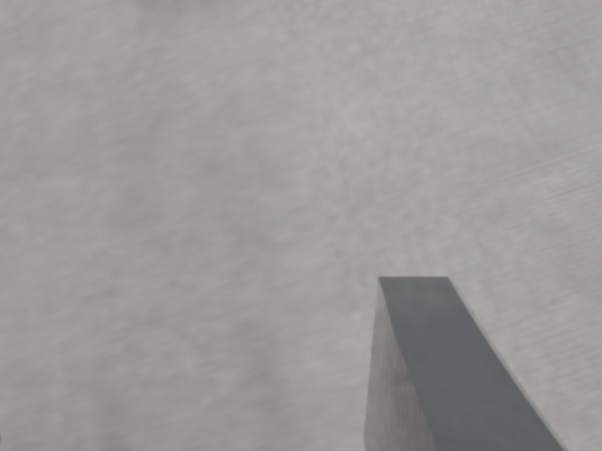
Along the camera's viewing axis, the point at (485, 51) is 325 mm out.
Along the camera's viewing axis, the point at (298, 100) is 334 mm out.
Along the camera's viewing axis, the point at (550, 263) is 298 mm out.
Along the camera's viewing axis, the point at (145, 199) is 335 mm out.
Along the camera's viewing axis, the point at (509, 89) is 319 mm out.
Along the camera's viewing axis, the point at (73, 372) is 320 mm out.
